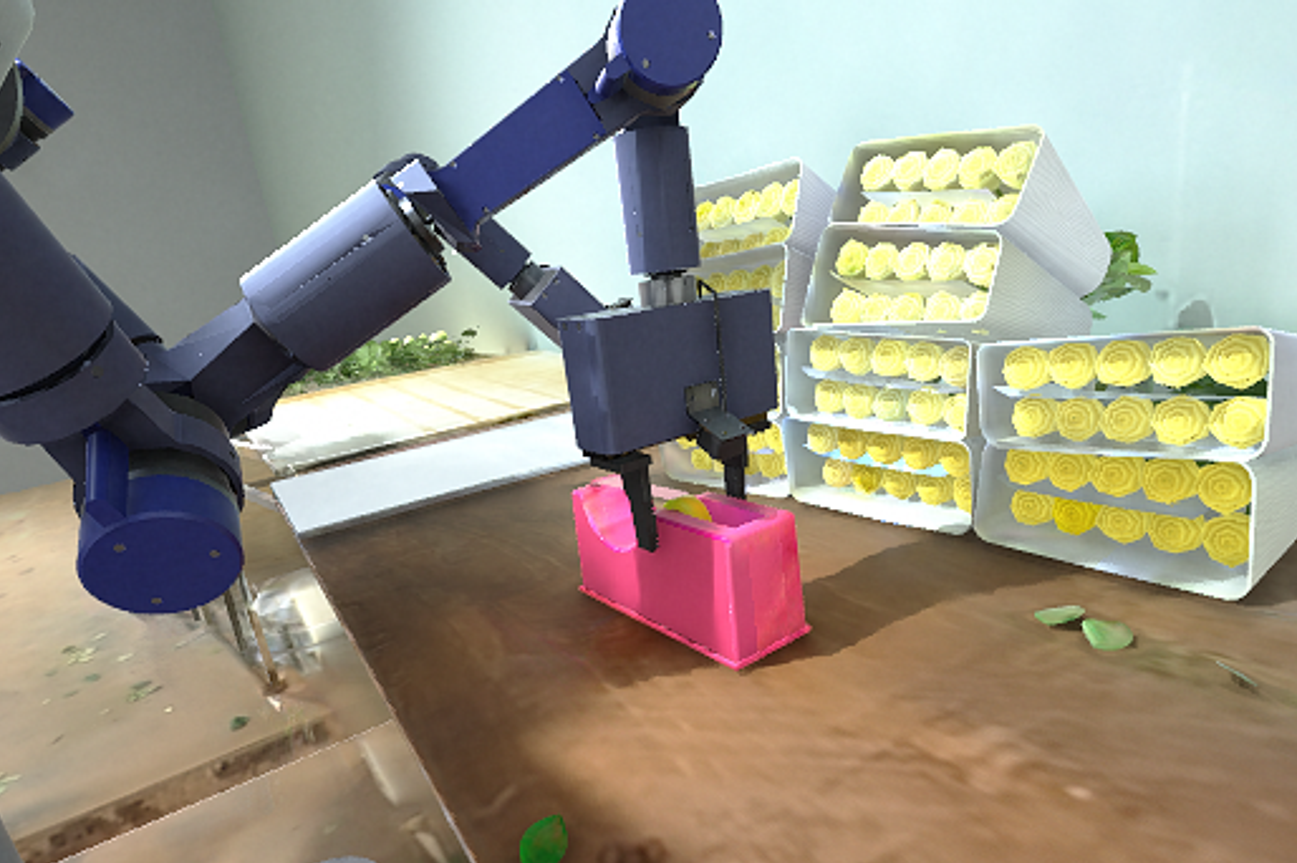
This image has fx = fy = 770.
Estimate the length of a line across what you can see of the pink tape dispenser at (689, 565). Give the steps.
True size ≈ 10.7 cm
Opposite edges: (672, 637), (707, 492)
Apparent size = √((707 - 672)² + (637 - 492)²) = 149 px
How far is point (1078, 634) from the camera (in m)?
0.492
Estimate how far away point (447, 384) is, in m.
1.987
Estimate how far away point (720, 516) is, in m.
0.545
